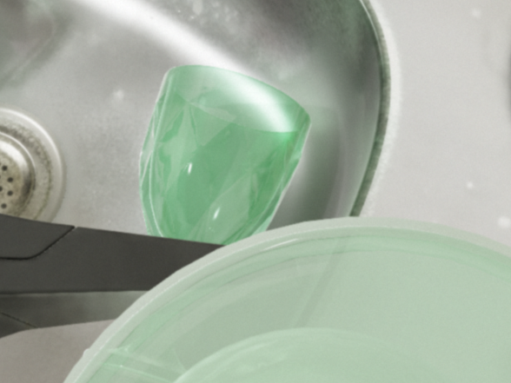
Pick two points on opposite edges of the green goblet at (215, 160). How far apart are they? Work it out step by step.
True size ≈ 7.7 cm
Opposite edges: (144, 138), (290, 183)
Size in the image = √((290 - 144)² + (183 - 138)²) = 153 px
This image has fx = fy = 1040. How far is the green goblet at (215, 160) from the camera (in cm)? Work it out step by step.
Depth = focal length · true size / size in the image = 1040 · 7.7 / 153 = 52.3 cm
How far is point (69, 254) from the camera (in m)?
0.164
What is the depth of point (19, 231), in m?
0.163
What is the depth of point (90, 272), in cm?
16.4
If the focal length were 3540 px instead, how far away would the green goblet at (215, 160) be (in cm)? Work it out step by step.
Depth = focal length · true size / size in the image = 3540 · 7.7 / 153 = 178.2 cm
